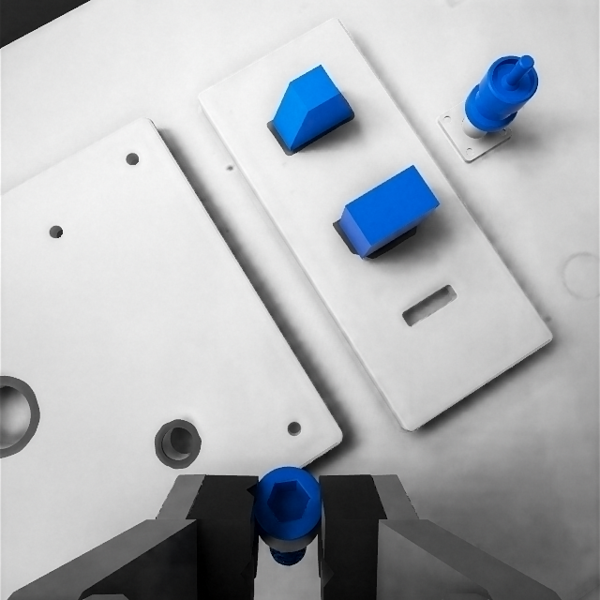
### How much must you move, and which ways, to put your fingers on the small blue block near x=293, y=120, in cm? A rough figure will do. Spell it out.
zero centimetres to the right, nine centimetres up, four centimetres forward

